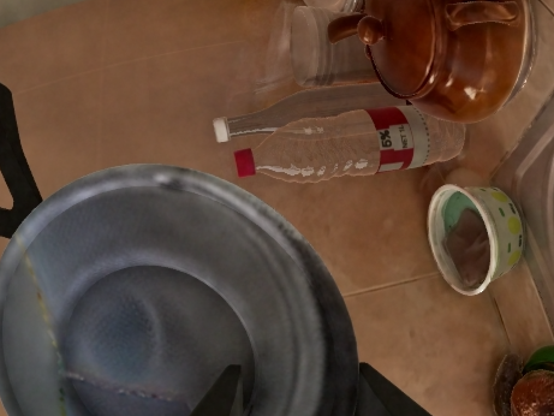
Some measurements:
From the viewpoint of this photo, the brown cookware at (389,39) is 37 centimetres away.
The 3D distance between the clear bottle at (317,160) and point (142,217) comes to 38 centimetres.
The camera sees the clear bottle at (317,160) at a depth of 46 centimetres.
